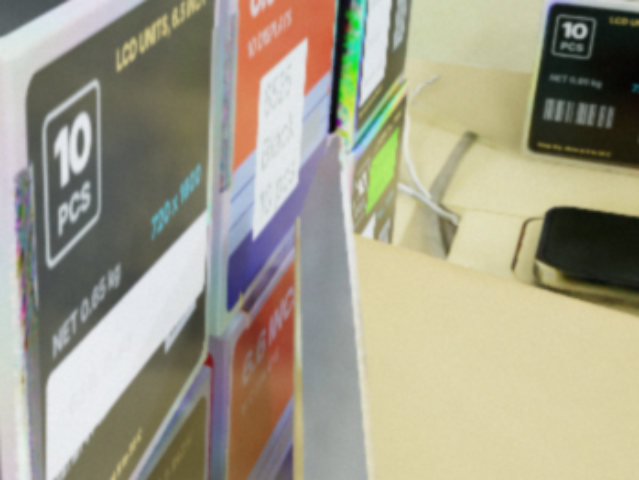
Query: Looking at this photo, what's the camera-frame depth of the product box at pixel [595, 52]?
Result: 24.8 inches
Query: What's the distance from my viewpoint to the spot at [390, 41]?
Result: 16.8 inches
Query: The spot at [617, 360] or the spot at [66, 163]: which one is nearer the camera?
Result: the spot at [66, 163]
